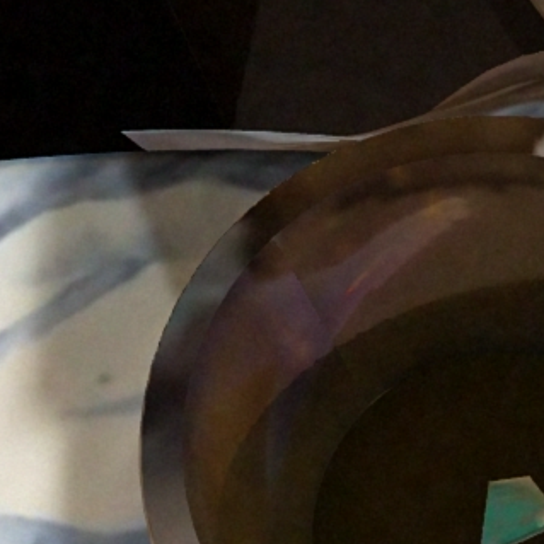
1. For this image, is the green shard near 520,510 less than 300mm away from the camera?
yes
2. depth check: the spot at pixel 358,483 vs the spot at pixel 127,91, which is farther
The spot at pixel 127,91, by depth.
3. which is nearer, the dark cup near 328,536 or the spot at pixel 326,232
The spot at pixel 326,232, by the look of it.
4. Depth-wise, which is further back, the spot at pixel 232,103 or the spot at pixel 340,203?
The spot at pixel 232,103 sits farther back.
